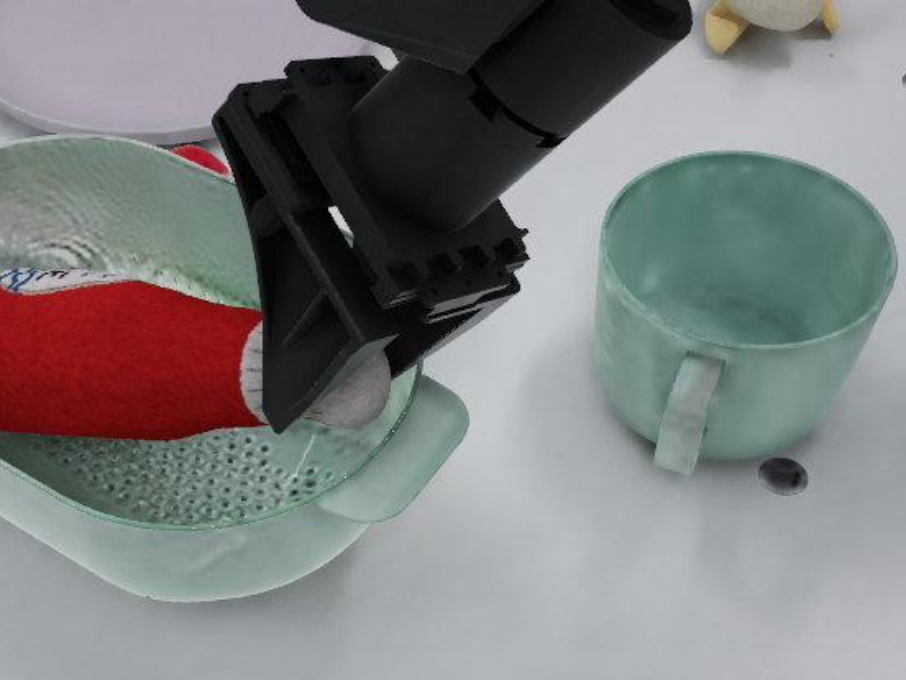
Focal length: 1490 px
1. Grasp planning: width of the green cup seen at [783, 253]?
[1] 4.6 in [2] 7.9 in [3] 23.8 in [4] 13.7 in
[1]
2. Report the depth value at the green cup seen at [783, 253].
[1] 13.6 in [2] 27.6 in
[2]
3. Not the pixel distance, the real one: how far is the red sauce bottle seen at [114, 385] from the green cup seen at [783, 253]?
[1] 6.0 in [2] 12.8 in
[2]
